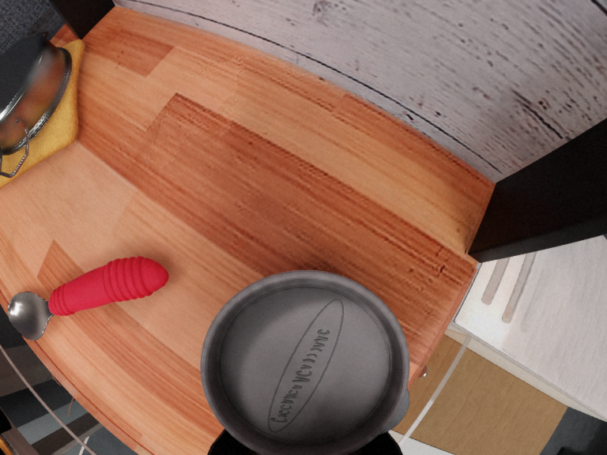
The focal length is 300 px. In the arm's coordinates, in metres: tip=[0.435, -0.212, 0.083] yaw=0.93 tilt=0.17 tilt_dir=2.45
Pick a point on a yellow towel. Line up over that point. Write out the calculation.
Yellow towel: at (67, 132)
Going straight down, the gripper lands at: (304, 404)
Gap right in the image ~ -0.158 m
Gap up in the image ~ 0.155 m
Image right, in the arm's axes = (cos(yaw), sin(yaw)) = (cos(0.93), sin(0.93)) = (0.598, 0.802)
Image up, in the arm's axes = (-sin(yaw), cos(yaw)) = (-0.802, 0.598)
Move = gap right * image right + gap up * image up = -0.158 * (0.598, 0.802) + 0.155 * (-0.802, 0.598) = (-0.219, -0.034) m
Goal = tip + move = (0.435, -0.212) + (-0.219, -0.034) = (0.216, -0.246) m
Distance to move = sqrt((-0.219)**2 + (-0.034)**2) = 0.222 m
Lined up before moving (within 0.02 m)? 0.222 >= 0.02, so no
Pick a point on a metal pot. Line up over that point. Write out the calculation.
Metal pot: at (45, 65)
Going straight down, the gripper lands at: (304, 404)
Gap right in the image ~ -0.179 m
Gap up in the image ~ 0.200 m
Image right, in the arm's axes = (cos(yaw), sin(yaw)) = (cos(0.93), sin(0.93)) = (0.598, 0.802)
Image up, in the arm's axes = (-sin(yaw), cos(yaw)) = (-0.802, 0.598)
Move = gap right * image right + gap up * image up = -0.179 * (0.598, 0.802) + 0.200 * (-0.802, 0.598) = (-0.267, -0.024) m
Goal = tip + move = (0.435, -0.212) + (-0.267, -0.024) = (0.168, -0.236) m
Distance to move = sqrt((-0.267)**2 + (-0.024)**2) = 0.268 m
Lined up before moving (within 0.02 m)? 0.268 >= 0.02, so no
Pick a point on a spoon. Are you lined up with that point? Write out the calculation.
Spoon: at (31, 318)
Going straight down, the gripper lands at: (304, 404)
Gap right in the image ~ -0.186 m
Gap up in the image ~ 0.029 m
Image right, in the arm's axes = (cos(yaw), sin(yaw)) = (cos(0.93), sin(0.93)) = (0.598, 0.802)
Image up, in the arm's axes = (-sin(yaw), cos(yaw)) = (-0.802, 0.598)
Move = gap right * image right + gap up * image up = -0.186 * (0.598, 0.802) + 0.029 * (-0.802, 0.598) = (-0.134, -0.132) m
Goal = tip + move = (0.435, -0.212) + (-0.134, -0.132) = (0.301, -0.344) m
Distance to move = sqrt((-0.134)**2 + (-0.132)**2) = 0.188 m
Lined up (within 0.02 m)? 0.188 >= 0.02, so no
